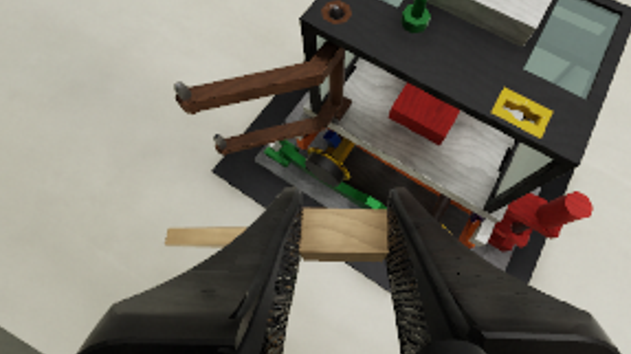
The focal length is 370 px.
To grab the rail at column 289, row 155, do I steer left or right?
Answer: Left.
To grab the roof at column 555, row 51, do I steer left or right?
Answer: Right.
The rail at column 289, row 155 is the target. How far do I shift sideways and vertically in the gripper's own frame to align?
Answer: 5.0 cm left; 7.3 cm down.
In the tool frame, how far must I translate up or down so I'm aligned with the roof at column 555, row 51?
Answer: 3.9 cm up.
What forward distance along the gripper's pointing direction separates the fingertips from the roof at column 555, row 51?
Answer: 8.4 cm.
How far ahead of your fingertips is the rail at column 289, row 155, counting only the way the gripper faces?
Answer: 20.1 cm.
